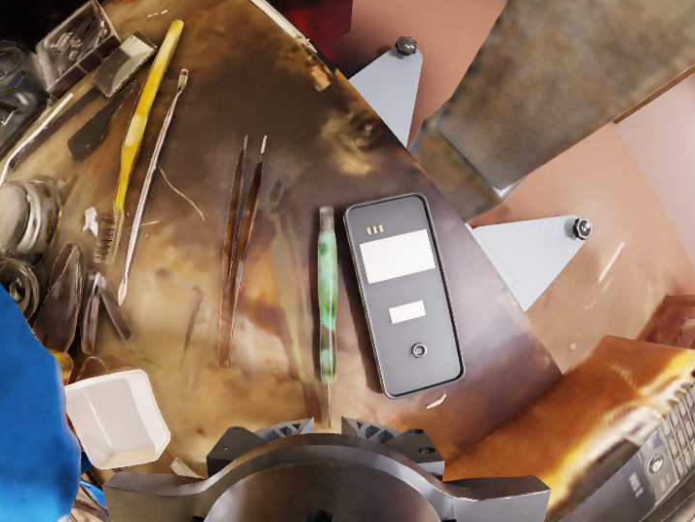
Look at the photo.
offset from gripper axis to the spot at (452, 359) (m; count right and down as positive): (0.072, -0.029)
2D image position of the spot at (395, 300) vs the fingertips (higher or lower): higher
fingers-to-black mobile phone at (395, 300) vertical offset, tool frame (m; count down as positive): -0.065
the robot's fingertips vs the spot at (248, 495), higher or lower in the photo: higher
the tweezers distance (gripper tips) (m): 0.095
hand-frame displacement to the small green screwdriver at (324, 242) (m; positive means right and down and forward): (-0.002, -0.097, 0.005)
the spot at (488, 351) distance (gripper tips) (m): 0.106
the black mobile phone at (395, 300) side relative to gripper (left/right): right
